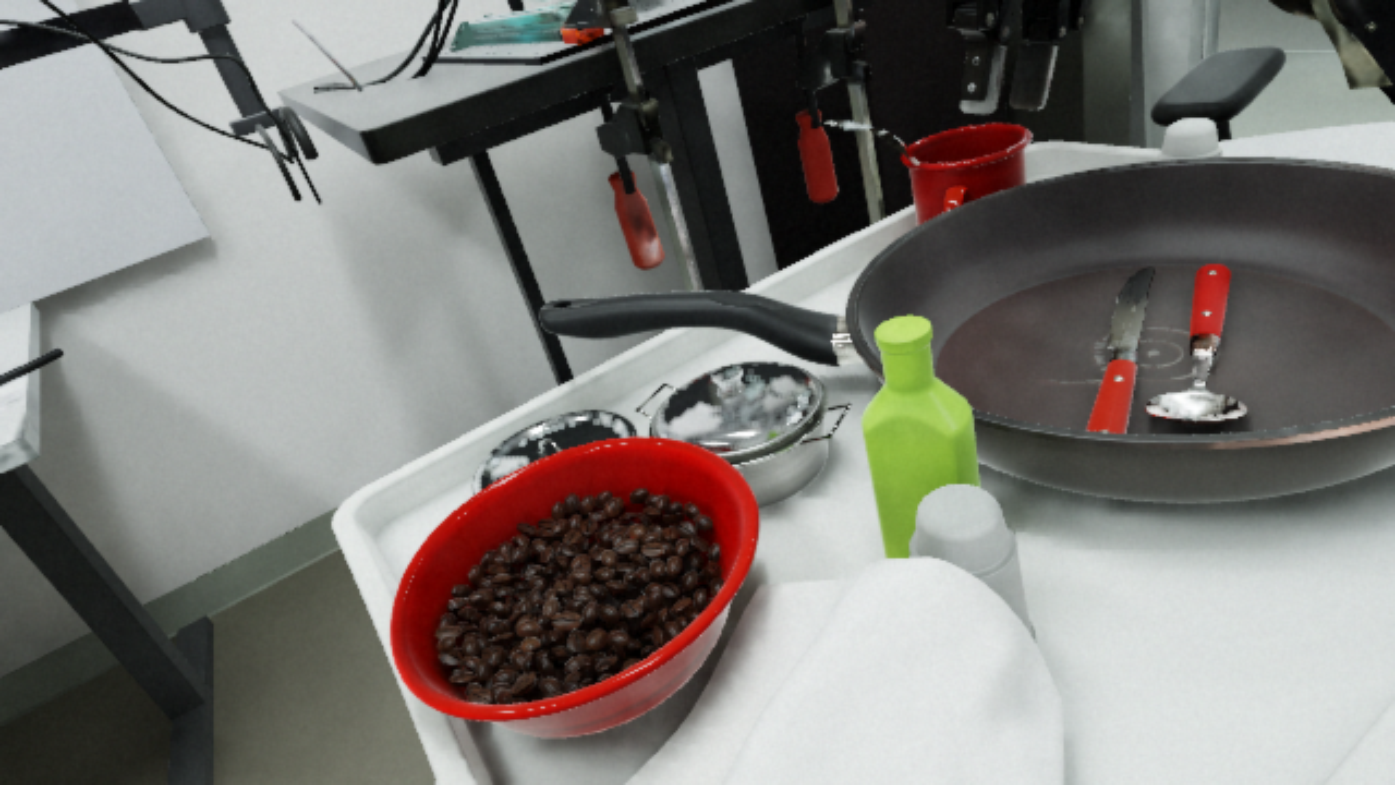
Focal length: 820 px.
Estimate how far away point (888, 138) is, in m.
0.568
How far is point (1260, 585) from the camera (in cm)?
31.4
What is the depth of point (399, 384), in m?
1.821
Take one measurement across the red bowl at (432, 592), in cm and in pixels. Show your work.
Physical size ≈ 15.4 cm
Edges: (403, 680), (756, 503)
Size in pixels = sqrt((756 - 403)^2 + (680 - 503)^2) = 395 px
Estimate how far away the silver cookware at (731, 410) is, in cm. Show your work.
Physical size ≈ 9.4 cm
Edges: (652, 430), (821, 388)
Size in pixels = sqrt((821 - 652)^2 + (430 - 388)^2) = 174 px
Depth = focal length * physical size / size in pixels = 820 * 9.4 / 174 = 44.3 cm
